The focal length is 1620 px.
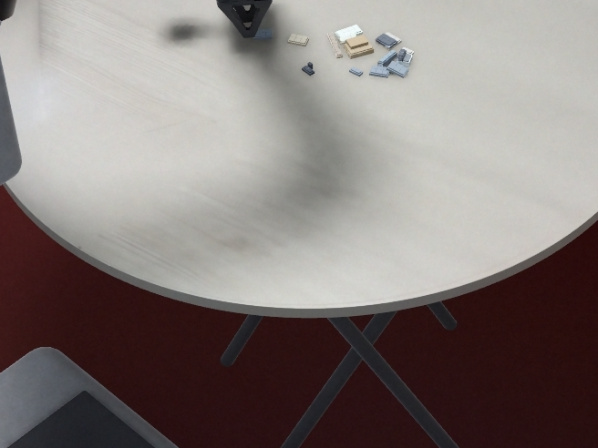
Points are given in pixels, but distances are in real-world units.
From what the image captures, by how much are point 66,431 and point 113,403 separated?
3.32 inches

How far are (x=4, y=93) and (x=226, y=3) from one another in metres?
0.38

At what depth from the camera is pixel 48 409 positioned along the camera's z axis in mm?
2362

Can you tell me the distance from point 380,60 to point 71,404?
0.73 meters

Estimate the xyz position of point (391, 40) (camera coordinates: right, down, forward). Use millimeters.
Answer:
(116, -230, 2021)

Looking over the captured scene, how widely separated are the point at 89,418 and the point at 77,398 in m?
0.04

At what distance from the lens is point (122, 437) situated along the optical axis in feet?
7.59

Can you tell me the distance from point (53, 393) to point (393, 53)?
0.76m

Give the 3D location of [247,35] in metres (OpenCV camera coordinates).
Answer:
(-0.064, -0.235, 2.021)

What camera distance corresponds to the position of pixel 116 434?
2.32 metres

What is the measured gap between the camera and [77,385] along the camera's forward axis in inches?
94.14

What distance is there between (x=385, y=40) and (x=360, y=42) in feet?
0.11

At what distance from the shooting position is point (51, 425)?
2.33m

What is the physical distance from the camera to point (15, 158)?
5.683 ft

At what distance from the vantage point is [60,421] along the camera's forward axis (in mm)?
2337

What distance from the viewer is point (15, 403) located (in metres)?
2.37

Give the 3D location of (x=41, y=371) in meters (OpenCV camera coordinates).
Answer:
(-0.382, 0.218, 2.413)

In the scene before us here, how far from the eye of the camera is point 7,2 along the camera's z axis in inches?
57.01
